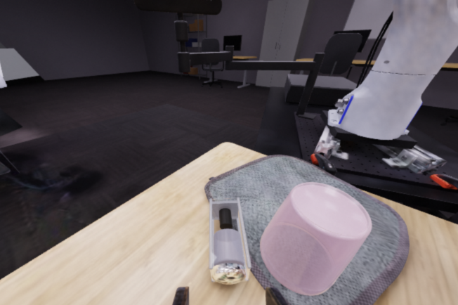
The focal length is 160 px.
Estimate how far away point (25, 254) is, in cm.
89.5
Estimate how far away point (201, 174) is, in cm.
29.4
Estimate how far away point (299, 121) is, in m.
0.666
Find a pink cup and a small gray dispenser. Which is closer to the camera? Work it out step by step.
Pink cup: at (316, 234), depth ~ 11.2 cm
Small gray dispenser: at (225, 254), depth ~ 14.4 cm
Comparison: 11.2 < 14.4
Closer: pink cup
